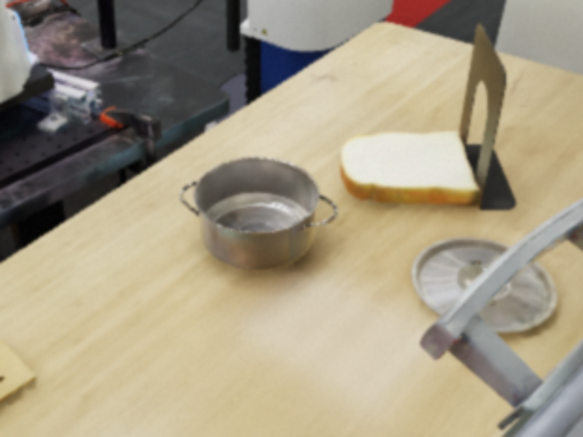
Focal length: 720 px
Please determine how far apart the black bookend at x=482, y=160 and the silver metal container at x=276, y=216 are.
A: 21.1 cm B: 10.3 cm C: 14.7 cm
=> A
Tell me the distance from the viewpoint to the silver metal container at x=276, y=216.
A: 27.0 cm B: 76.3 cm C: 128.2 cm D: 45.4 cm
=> B
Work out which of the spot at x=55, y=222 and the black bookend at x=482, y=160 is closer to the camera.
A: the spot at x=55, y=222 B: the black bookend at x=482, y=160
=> B
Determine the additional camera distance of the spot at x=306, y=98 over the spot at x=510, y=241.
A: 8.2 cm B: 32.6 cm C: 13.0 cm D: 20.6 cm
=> D
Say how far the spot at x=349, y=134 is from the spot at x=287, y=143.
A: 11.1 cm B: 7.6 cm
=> B
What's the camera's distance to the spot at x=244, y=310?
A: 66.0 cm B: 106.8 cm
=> A
